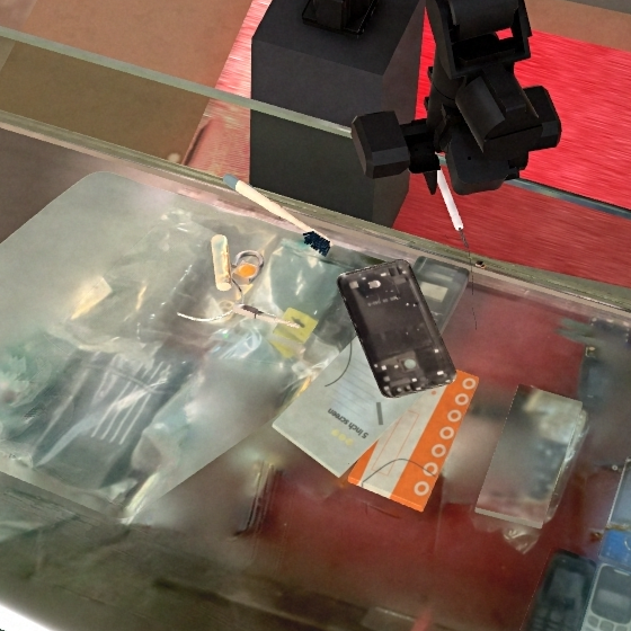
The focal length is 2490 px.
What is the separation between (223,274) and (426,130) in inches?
8.99

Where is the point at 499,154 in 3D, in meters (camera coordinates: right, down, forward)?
(0.160, -0.140, 2.167)

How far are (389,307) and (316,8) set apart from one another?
1.246 ft

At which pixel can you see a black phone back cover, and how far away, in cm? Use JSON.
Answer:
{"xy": [401, 346], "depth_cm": 226.5}

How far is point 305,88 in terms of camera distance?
2.53 m

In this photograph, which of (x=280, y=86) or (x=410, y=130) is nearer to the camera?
(x=410, y=130)

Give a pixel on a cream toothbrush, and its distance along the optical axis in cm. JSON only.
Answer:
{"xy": [318, 237], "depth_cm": 232.7}

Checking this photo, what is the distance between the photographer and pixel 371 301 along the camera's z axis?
90.38 inches

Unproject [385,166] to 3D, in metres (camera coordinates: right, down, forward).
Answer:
(0.064, -0.135, 2.256)

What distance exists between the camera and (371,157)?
2.25 metres

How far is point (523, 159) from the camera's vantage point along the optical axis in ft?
7.31

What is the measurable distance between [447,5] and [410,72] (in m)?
0.49

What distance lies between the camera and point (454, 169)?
87.67 inches

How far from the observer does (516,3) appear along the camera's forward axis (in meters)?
2.14

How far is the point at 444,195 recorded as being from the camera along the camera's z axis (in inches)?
93.28

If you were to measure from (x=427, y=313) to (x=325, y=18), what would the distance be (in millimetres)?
372

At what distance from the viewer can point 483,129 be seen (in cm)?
214.3

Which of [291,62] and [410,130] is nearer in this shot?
[410,130]

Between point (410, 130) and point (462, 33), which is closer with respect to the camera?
point (462, 33)
